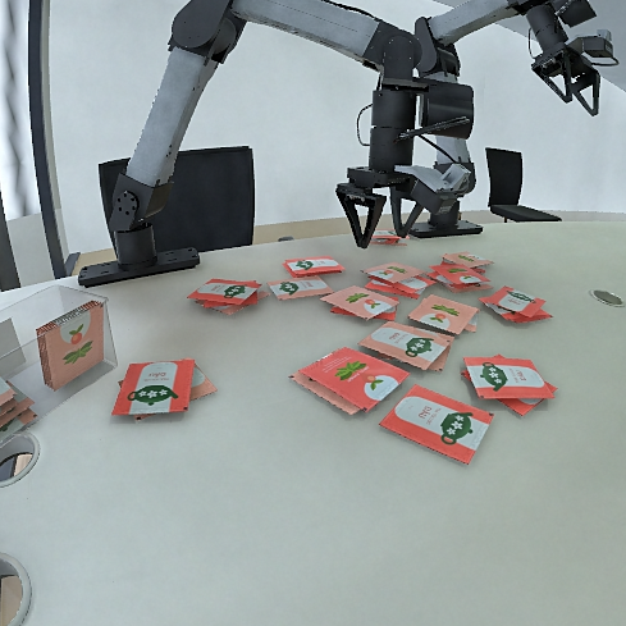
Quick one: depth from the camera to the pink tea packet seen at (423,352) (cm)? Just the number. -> 37.3
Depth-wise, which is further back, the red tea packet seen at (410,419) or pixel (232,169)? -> pixel (232,169)
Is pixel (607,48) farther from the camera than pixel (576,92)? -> no
